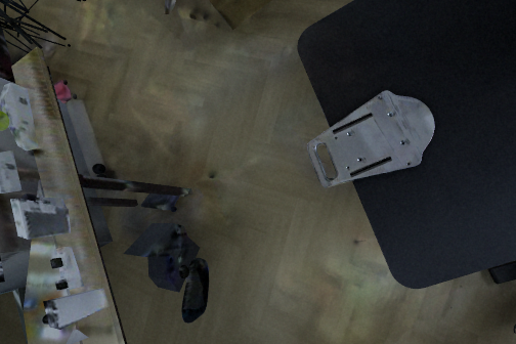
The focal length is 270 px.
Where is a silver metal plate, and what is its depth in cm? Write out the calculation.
Position in the image: (380, 135)
Edge pixels: (308, 150), (433, 121)
Size in the image = sqrt((433 - 308)**2 + (150 - 121)**2) = 128 px
Real size ~ 28.3 cm
Distance = focal length * real size / size in the image = 270 * 28.3 / 128 = 59.7 cm
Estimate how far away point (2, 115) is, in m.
0.920
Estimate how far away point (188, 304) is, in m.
1.023
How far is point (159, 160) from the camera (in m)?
1.699
